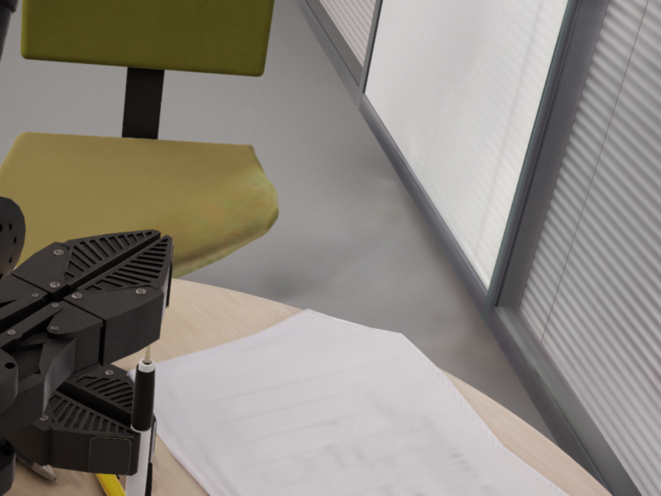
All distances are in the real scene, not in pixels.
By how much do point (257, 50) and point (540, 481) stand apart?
45.97 inches

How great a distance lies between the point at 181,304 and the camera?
0.970m

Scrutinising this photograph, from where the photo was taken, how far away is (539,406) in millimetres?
2206

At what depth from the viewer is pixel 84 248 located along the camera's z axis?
52.2 centimetres

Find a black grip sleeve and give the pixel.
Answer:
(141,382)

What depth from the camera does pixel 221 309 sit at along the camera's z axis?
0.973 meters

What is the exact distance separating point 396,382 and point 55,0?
1072mm

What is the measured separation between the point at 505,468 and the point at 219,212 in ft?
3.129

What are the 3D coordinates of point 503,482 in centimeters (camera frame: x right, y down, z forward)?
(12.6, 17.1, 82.9)

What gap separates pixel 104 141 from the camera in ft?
6.117

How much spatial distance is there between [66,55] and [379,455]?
1155 millimetres

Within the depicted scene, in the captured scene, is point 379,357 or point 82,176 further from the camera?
point 82,176

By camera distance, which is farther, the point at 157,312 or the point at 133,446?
the point at 133,446

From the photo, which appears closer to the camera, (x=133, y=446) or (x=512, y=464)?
(x=133, y=446)

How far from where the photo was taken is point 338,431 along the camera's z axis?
85.1 centimetres

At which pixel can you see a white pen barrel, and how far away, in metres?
[142, 484], 0.620 metres

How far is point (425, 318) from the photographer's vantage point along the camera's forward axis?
2441 millimetres

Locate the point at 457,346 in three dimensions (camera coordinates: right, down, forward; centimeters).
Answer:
(26.4, 20.5, 236.6)

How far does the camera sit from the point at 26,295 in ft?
1.580
